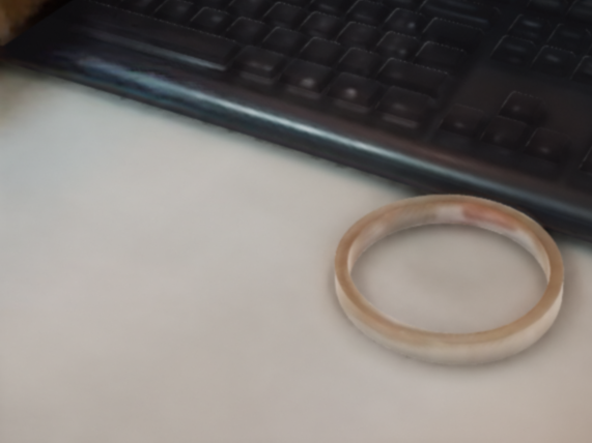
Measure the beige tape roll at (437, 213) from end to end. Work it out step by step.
Actual span ~ 8.7 cm
Edge pixels: (335, 279), (562, 279)
Apparent span = 562 - 335 = 227 px
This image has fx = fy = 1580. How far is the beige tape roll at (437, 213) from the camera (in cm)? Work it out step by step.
Depth = focal length * actual span / apparent span = 1580 * 8.7 / 227 = 60.6 cm
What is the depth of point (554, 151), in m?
0.65
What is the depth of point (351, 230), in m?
0.62
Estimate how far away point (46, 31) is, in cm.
73.1
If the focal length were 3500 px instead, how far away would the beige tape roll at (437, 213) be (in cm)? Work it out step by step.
Depth = focal length * actual span / apparent span = 3500 * 8.7 / 227 = 134.1 cm
